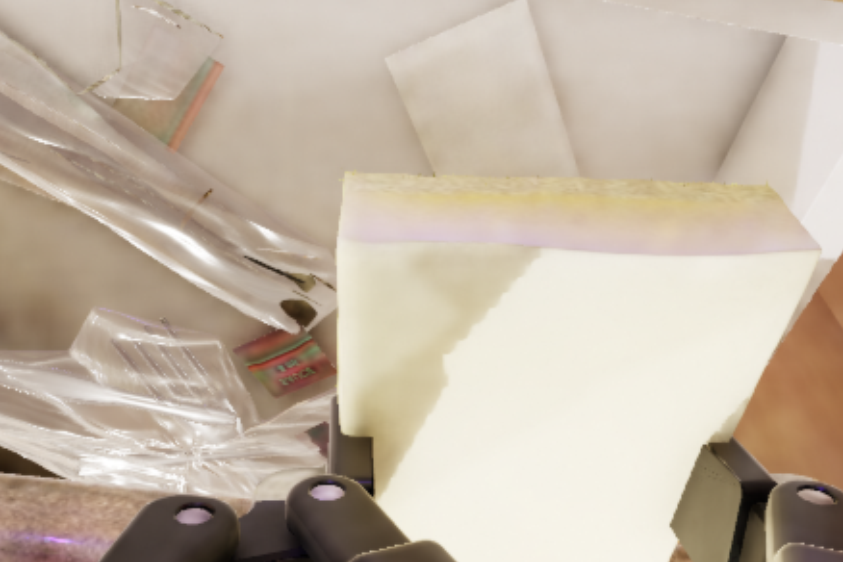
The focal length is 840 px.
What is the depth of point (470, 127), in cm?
26.5
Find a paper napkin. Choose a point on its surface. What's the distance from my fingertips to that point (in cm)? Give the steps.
Where the fingertips would meet: at (508, 431), depth ~ 17.2 cm
Paper napkin: at (484, 79), depth ~ 25.4 cm
Forward = object depth - fingertip depth = 25.4 - 17.2 = 8.2 cm
Right of the fingertips ~ 0.6 cm
Down from the fingertips ~ -10.2 cm
Straight-line distance = sqrt(forward**2 + right**2 + down**2) = sqrt(8.2**2 + 0.6**2 + (-10.2)**2) = 13.1 cm
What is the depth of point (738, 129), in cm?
26.9
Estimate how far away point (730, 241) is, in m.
0.121
